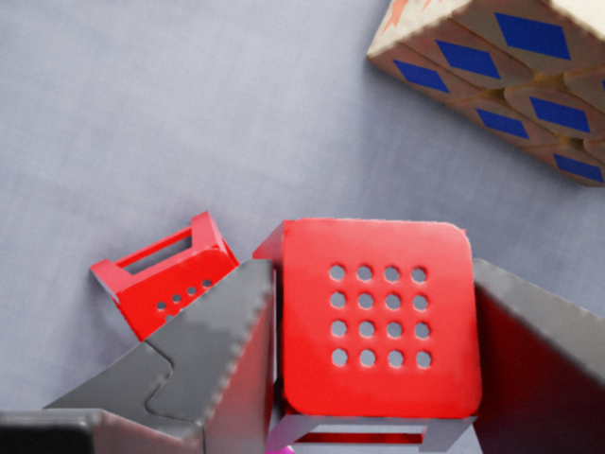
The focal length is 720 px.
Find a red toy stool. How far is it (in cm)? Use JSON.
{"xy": [447, 264], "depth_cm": 9.4}
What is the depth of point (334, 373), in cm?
8.9
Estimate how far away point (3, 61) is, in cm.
19.2
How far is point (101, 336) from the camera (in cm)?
20.3
